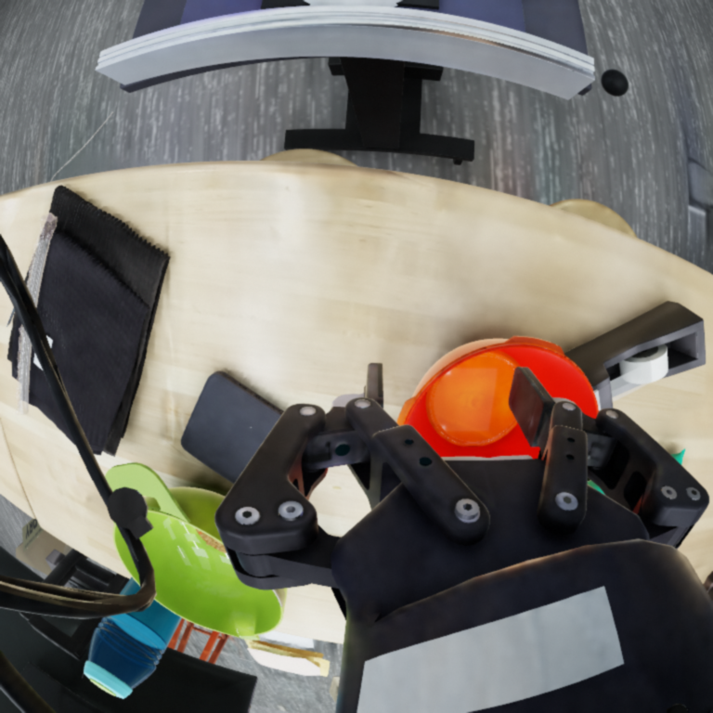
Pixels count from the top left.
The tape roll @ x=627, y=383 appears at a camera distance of 20.4 cm.
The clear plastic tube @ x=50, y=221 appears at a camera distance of 22.3 cm.
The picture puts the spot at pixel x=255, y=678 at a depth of 81.4 cm.
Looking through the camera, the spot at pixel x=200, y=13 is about 22.7 cm away.
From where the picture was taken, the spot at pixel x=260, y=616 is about 29.9 cm away.
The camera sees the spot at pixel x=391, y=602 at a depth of 5.5 cm.
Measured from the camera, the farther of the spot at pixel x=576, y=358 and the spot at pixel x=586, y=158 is the spot at pixel x=586, y=158.
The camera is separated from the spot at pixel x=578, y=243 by 23.4 cm.
